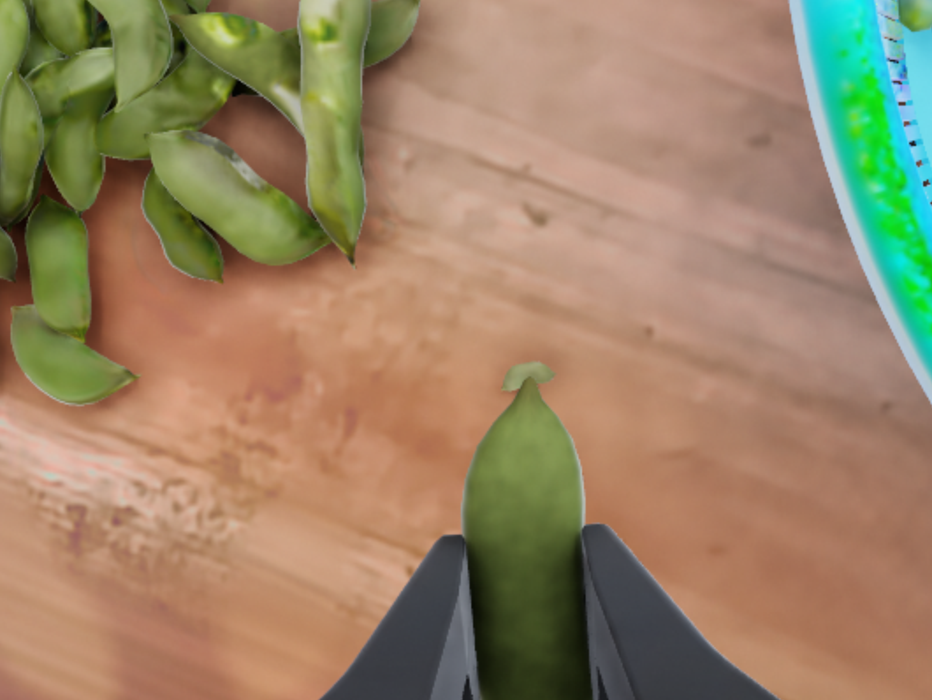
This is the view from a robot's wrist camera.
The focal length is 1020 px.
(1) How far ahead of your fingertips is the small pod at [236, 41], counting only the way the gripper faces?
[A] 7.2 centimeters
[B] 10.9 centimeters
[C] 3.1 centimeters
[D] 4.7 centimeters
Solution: B
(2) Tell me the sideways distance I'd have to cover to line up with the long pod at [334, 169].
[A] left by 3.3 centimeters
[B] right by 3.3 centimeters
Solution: A
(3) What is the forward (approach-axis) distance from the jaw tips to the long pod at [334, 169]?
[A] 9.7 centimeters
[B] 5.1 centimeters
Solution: A
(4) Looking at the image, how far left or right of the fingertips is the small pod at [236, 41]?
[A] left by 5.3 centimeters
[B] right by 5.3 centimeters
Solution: A
